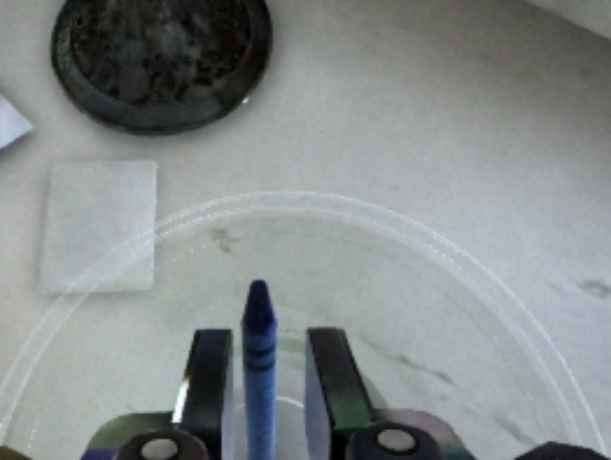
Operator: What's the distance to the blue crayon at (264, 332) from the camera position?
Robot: 12.5 cm
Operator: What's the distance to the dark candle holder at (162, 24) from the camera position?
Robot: 21.0 cm
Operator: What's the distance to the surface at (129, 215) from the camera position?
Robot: 21.0 cm
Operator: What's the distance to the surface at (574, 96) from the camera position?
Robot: 24.3 cm
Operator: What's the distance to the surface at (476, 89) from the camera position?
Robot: 24.1 cm
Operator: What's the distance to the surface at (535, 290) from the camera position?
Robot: 21.5 cm
